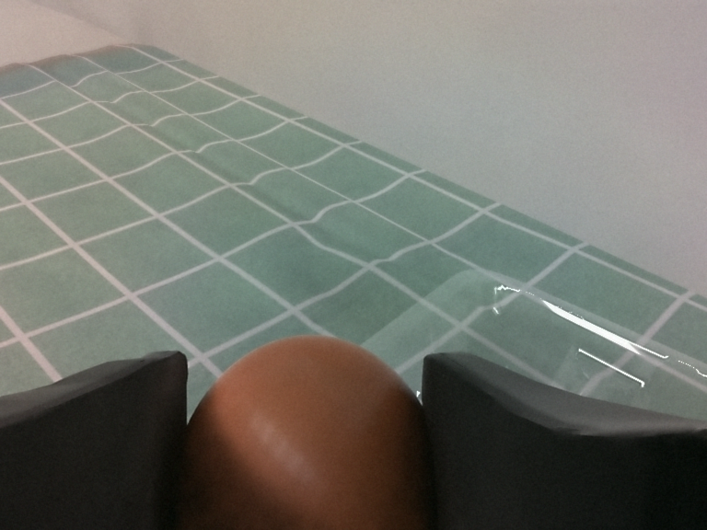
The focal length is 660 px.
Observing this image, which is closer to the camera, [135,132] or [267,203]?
[267,203]

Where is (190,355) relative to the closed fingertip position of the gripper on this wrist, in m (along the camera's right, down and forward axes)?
(-0.047, 0.008, 0.114)

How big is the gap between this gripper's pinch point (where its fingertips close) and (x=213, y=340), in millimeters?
127

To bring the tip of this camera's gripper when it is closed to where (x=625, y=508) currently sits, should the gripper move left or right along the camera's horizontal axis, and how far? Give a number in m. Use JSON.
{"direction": "right", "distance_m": 0.022}

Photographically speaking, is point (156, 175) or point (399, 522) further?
point (156, 175)

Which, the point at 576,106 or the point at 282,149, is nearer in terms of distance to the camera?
the point at 576,106

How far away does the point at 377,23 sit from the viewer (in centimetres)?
33.8

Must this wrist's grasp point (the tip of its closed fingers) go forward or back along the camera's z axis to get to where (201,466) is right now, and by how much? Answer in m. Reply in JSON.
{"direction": "back", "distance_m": 0.018}

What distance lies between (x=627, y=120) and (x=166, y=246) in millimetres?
194

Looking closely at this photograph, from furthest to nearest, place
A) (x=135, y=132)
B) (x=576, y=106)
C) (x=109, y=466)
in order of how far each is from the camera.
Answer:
(x=135, y=132) > (x=576, y=106) > (x=109, y=466)

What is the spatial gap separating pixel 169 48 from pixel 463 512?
488 millimetres

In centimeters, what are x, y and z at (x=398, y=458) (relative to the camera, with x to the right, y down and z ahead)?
(0.6, 2.5, 8.4)

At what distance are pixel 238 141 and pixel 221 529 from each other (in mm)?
310

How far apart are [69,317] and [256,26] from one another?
0.820 ft

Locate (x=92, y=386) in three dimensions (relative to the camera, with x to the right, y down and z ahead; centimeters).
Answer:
(-2.8, 1.3, 7.1)

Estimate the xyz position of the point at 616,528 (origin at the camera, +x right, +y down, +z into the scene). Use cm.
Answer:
(1.5, 1.5, 3.8)

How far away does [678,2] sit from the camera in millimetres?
232

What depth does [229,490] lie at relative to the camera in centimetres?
8.1

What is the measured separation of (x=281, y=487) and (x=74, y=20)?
24.20 inches

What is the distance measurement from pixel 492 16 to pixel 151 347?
7.84 inches

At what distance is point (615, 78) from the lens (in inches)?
10.18

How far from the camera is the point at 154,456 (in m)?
0.086

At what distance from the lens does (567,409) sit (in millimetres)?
60

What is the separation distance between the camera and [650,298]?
0.254 metres

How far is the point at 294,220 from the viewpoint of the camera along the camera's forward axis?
294 millimetres

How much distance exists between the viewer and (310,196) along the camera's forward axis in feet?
1.024

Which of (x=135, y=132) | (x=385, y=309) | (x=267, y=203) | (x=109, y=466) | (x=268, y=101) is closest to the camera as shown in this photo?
(x=109, y=466)
